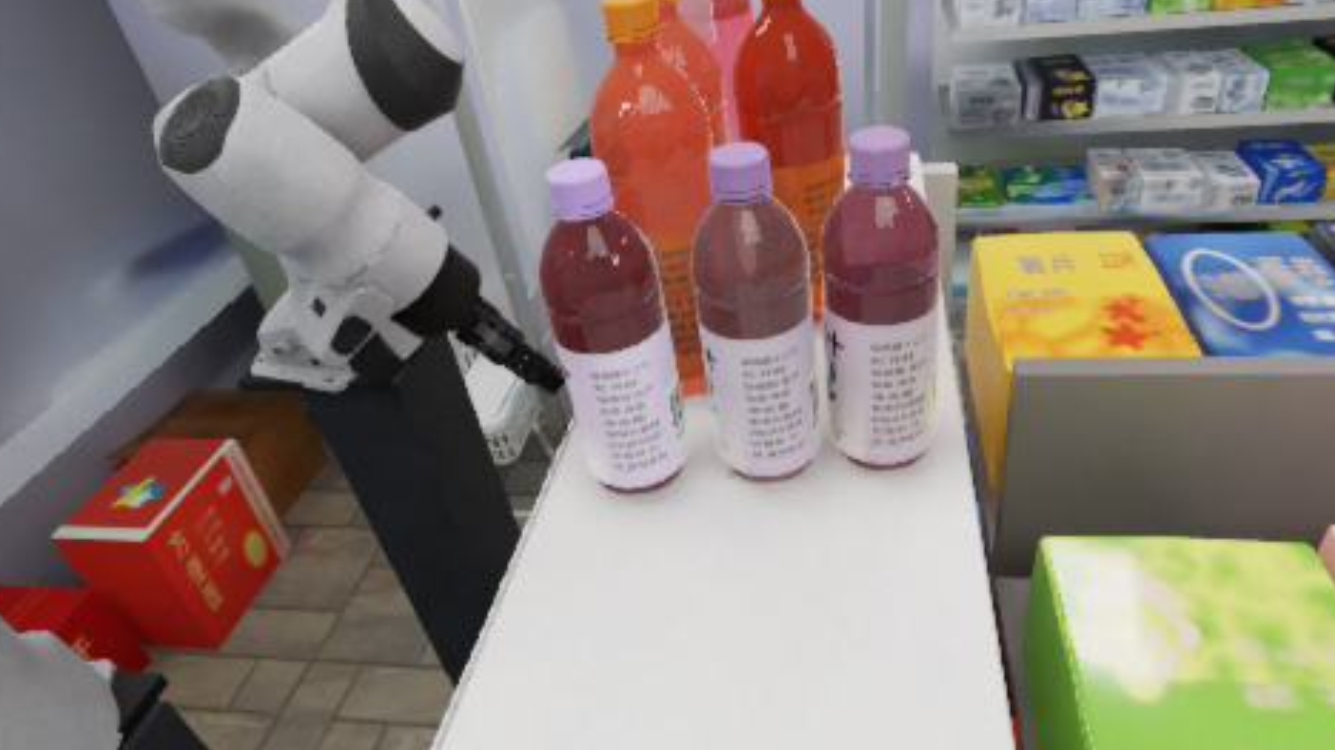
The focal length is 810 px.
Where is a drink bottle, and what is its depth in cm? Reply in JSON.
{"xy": [885, 238], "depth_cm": 40.2}
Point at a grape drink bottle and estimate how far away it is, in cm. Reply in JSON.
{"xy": [623, 280], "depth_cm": 41.3}
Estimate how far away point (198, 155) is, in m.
0.487
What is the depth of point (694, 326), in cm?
53.0
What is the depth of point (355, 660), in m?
2.161
